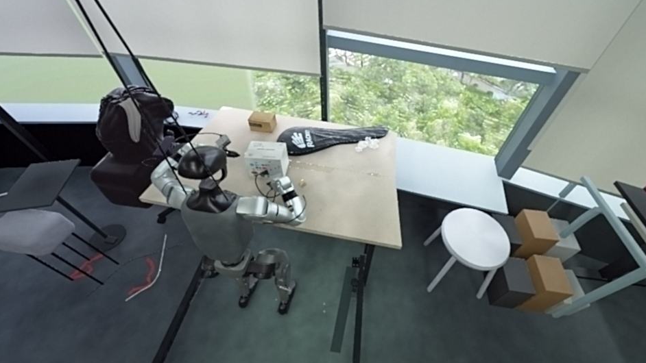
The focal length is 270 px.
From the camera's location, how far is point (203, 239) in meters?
1.045

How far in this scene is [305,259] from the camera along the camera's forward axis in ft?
6.491

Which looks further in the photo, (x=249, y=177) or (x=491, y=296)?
(x=491, y=296)

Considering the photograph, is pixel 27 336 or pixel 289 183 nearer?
pixel 289 183

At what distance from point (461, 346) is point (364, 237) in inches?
41.70

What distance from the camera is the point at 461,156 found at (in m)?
1.883

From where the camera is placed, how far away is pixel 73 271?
2042mm

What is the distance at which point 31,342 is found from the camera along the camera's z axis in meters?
1.791

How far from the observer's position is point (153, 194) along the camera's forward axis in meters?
1.388

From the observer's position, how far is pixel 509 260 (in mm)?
1573

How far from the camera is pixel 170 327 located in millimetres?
1657

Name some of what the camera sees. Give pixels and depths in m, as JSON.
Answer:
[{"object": "black racket bag", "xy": [302, 143], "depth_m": 1.531}]

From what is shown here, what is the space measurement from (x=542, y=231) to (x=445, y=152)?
81.3 cm

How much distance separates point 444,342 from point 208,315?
1444mm

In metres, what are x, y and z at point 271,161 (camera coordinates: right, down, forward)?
(-0.224, -0.109, 1.322)

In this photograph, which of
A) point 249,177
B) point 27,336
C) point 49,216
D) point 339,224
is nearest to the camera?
point 339,224

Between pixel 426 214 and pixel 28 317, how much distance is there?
2.623 metres

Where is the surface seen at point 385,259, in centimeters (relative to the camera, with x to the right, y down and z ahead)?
(48.1, 55.9, 193.1)
